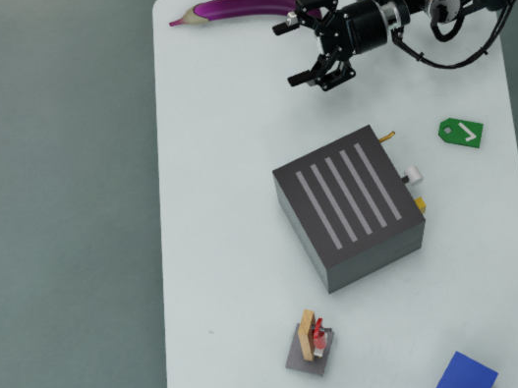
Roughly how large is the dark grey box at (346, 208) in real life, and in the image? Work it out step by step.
Real size ≈ 21.4 cm
Opposite edges: (297, 234), (419, 172)
Apparent size = √((419 − 297)² + (234 − 172)²) = 137 px
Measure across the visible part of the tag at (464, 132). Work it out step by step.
Real size ≈ 7.2 cm
Opposite edges: (439, 128), (481, 136)
Apparent size = √((481 − 439)² + (136 − 128)²) = 43 px
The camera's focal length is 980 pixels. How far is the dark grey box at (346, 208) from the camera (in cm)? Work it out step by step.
Depth = focal length × real size / apparent size = 980 × 21.4 / 137 = 153.1 cm
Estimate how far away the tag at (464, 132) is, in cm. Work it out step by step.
Depth = focal length × real size / apparent size = 980 × 7.2 / 43 = 164.1 cm
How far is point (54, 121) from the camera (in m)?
2.451
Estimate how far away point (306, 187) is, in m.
1.481
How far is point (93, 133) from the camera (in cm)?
244.3
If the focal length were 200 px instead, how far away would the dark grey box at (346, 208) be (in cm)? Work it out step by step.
Depth = focal length × real size / apparent size = 200 × 21.4 / 137 = 31.2 cm
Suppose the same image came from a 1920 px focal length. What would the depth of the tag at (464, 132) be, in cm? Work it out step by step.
Depth = focal length × real size / apparent size = 1920 × 7.2 / 43 = 321.5 cm
